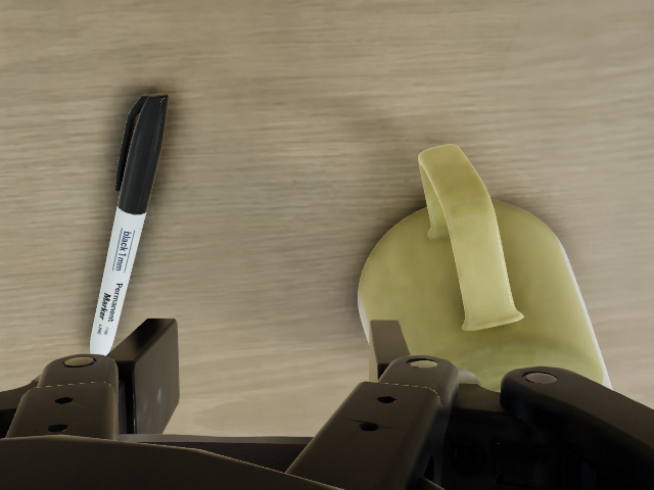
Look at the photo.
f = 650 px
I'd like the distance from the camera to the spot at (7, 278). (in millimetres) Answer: 310
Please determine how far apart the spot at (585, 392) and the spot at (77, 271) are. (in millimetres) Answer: 262
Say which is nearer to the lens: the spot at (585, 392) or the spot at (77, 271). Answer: spot at (585, 392)
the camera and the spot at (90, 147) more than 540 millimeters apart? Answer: no
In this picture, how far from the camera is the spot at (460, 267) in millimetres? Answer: 217
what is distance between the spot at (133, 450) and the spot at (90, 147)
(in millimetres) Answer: 274
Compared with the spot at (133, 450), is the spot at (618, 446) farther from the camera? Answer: yes
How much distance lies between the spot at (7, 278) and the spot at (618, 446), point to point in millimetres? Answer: 295
